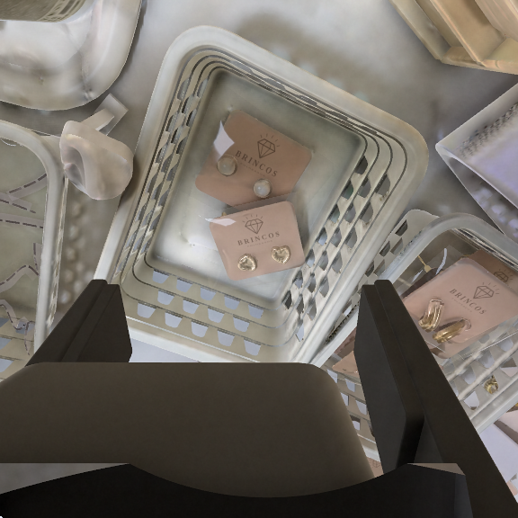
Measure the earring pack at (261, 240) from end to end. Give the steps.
Physical size ≈ 6.5 cm
Endpoints: (203, 252), (313, 231)
Size in the image = √((313 − 203)² + (252 − 231)²) = 112 px
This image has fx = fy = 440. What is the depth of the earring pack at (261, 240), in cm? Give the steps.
Depth = focal length × physical size ÷ size in the image = 440 × 6.5 ÷ 112 = 25.5 cm
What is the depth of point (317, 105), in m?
0.202
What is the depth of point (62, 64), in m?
0.226
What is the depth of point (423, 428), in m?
0.074
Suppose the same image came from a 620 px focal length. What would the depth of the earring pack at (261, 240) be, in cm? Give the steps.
Depth = focal length × physical size ÷ size in the image = 620 × 6.5 ÷ 112 = 36.0 cm
